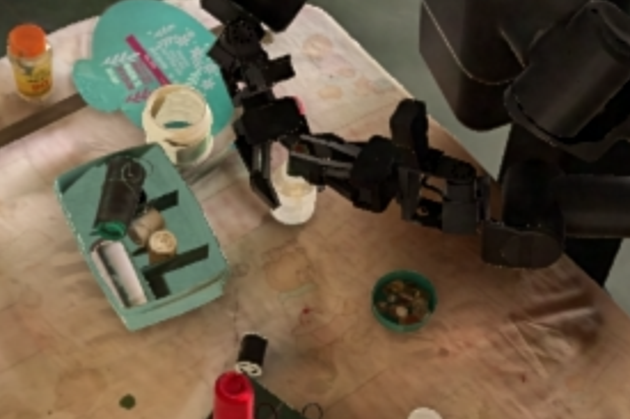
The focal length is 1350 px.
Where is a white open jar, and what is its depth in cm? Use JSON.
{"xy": [172, 97], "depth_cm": 183.2}
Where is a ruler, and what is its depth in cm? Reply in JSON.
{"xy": [26, 127], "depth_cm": 184.7}
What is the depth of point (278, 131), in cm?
174.7
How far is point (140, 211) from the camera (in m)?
1.770
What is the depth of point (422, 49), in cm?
174.3
